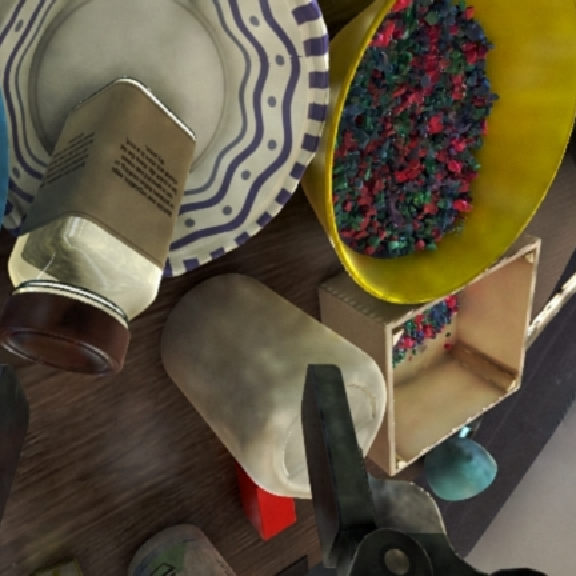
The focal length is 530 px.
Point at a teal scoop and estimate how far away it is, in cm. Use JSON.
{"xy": [455, 456], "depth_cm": 46.7}
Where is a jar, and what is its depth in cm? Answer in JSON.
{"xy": [104, 198], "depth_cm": 17.8}
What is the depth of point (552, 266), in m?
0.481
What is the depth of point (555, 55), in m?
0.283
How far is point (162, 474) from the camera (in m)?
0.344
